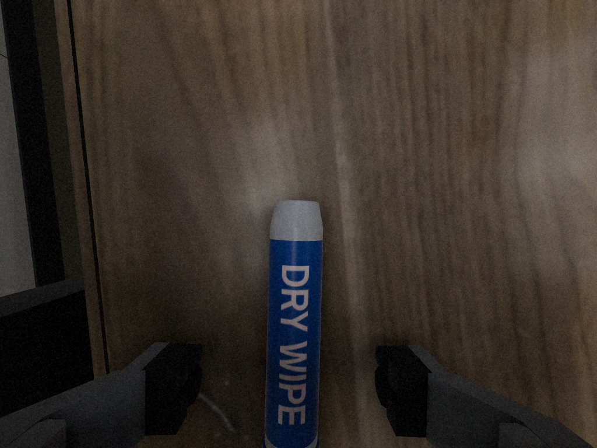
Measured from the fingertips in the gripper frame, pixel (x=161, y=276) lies 5 centimetres left, 3 centimetres up and 1 centimetre forward.
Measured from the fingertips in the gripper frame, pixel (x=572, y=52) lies 11 centimetres right, 12 centimetres up and 1 centimetre forward.
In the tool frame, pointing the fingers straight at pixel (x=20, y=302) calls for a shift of 37 centimetres left and 6 centimetres down.
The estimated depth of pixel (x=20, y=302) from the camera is 31 centimetres.
